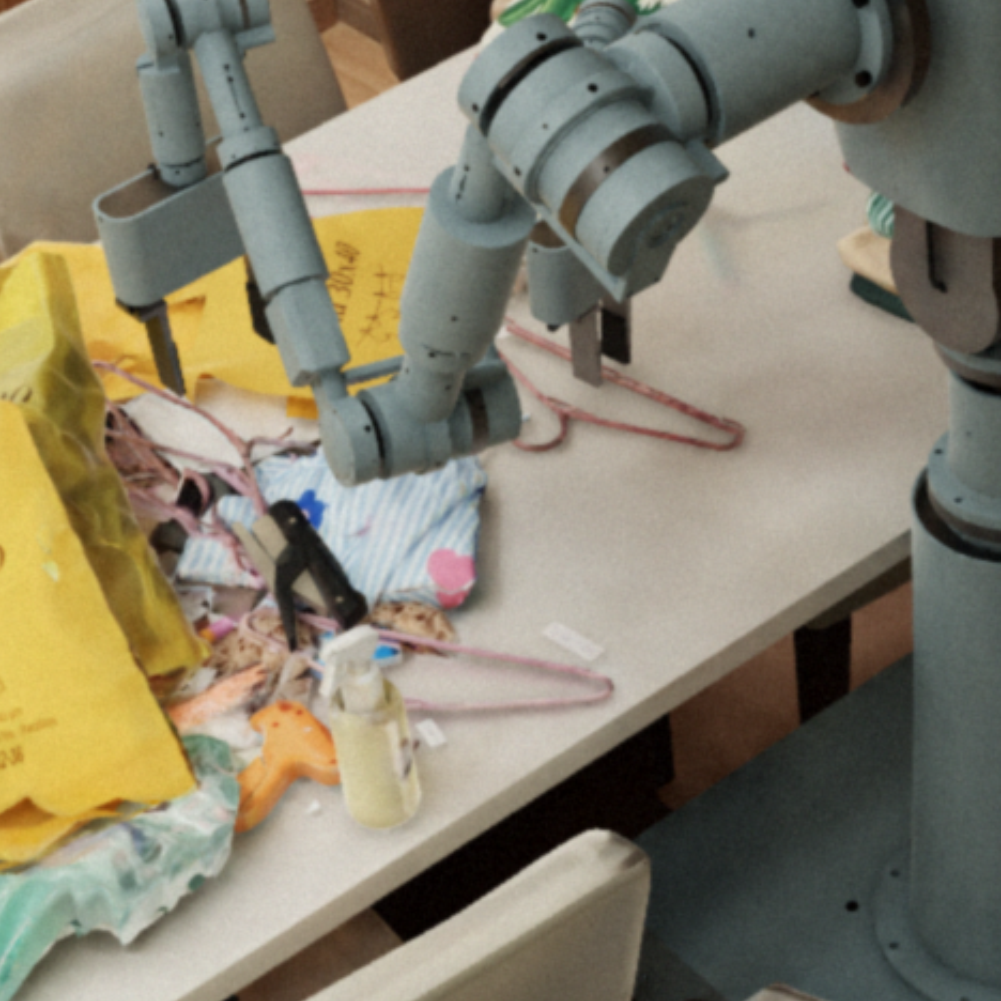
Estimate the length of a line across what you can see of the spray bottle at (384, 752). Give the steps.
Physical size ≈ 5.7 cm
Opposite edges: (338, 761), (412, 747)
Size in pixels = √((412 - 338)² + (761 - 747)²) = 75 px
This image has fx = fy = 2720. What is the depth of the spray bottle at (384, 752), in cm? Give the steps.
Distance from the camera = focal length × physical size / size in pixels = 2720 × 5.7 / 75 = 206.7 cm
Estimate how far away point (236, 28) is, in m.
2.03
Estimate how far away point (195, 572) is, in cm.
230.4
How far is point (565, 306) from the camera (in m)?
2.33
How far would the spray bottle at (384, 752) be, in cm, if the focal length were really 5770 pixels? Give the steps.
Distance from the camera = focal length × physical size / size in pixels = 5770 × 5.7 / 75 = 438.5 cm
